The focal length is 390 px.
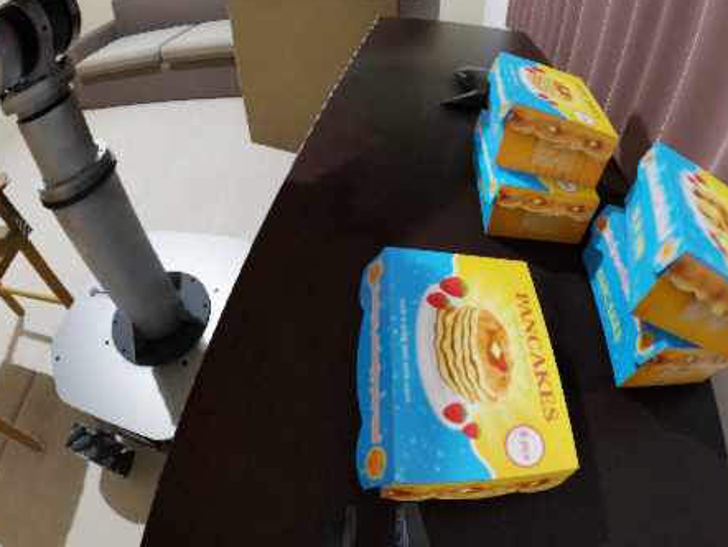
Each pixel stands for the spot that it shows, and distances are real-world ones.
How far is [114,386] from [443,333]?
0.734 m

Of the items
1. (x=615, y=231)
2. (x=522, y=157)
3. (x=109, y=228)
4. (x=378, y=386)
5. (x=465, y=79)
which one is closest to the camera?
(x=378, y=386)

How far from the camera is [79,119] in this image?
1.380ft

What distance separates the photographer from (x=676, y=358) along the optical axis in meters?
0.234

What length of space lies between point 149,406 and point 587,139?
31.83 inches

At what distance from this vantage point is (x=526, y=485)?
0.637 feet

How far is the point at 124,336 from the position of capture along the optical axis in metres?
0.732

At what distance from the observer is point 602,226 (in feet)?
1.099

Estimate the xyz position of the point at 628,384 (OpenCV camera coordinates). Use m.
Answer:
(0.233, 0.101, 0.280)

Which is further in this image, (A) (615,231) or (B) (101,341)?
(B) (101,341)

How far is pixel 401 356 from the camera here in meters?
0.226

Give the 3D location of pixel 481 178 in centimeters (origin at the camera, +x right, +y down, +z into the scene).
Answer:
(14.1, -11.3, 44.2)

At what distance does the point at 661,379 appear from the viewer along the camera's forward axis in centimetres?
27.1

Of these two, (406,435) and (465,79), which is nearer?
(406,435)

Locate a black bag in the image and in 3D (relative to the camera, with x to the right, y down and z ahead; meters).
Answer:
(478, 99), at (0.194, -0.294, 0.595)

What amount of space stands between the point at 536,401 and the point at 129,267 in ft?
2.093

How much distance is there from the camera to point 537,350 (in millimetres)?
240

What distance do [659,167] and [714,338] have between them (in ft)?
0.498

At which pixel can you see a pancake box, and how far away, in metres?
[656,355], 0.236 metres
